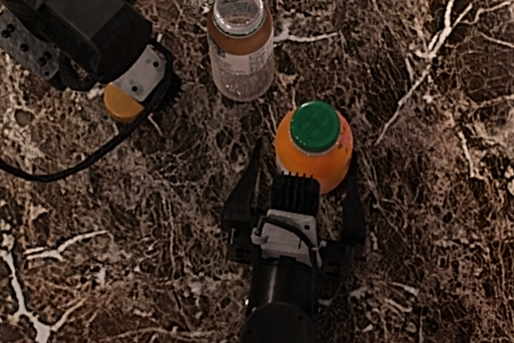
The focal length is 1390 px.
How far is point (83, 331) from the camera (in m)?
1.168
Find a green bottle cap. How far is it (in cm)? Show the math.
Location: (321, 119)
Endpoints: (315, 100), (315, 152)
Size in the image = 152 - 100 = 52 px
Real size ~ 4.1 cm
Distance = focal length * real size / size in the image = 1390 * 4.1 / 52 = 109.6 cm
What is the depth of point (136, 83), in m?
1.070
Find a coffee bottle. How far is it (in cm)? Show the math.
Location: (242, 80)
Endpoints: (209, 45), (272, 39)
Size in the image = sqrt((272 - 209)**2 + (45 - 39)**2) = 63 px
Real size ~ 5.1 cm
Distance = focal length * real size / size in the image = 1390 * 5.1 / 63 = 112.5 cm
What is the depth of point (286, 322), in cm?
102.6
